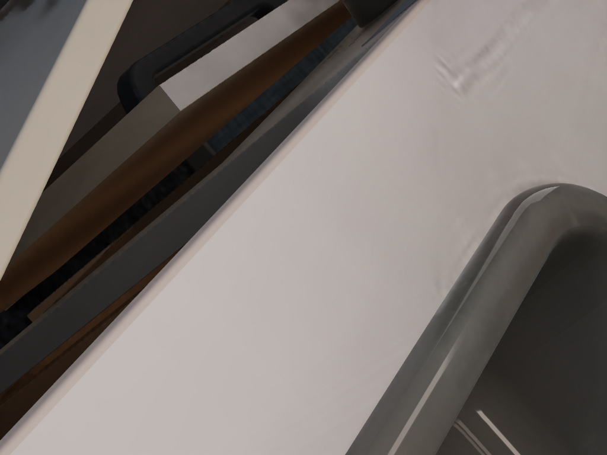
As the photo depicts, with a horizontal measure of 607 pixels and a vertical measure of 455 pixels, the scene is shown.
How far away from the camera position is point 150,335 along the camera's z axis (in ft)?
0.975

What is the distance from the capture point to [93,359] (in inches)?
11.25

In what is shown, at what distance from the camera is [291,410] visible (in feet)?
1.021

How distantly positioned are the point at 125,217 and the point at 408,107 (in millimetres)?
727

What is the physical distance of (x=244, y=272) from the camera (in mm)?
322

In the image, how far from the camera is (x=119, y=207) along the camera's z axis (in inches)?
30.06

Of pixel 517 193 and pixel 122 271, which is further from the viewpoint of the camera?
pixel 122 271

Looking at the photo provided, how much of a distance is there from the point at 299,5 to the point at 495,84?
15.5 centimetres

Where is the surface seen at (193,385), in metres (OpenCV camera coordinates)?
(-0.019, 0.028, 0.298)

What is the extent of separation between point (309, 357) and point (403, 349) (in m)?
0.028

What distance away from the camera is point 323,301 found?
333mm

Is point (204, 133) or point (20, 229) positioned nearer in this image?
point (20, 229)

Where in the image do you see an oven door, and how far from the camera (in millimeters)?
(217, 81), 510 millimeters

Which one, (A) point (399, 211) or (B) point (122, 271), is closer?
(A) point (399, 211)

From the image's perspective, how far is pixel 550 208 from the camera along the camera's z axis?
39.3 centimetres

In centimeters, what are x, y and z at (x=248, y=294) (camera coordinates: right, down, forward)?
(-1.0, 1.3, 31.9)

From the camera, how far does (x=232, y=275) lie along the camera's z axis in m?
0.319

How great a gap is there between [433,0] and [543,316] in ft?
0.275
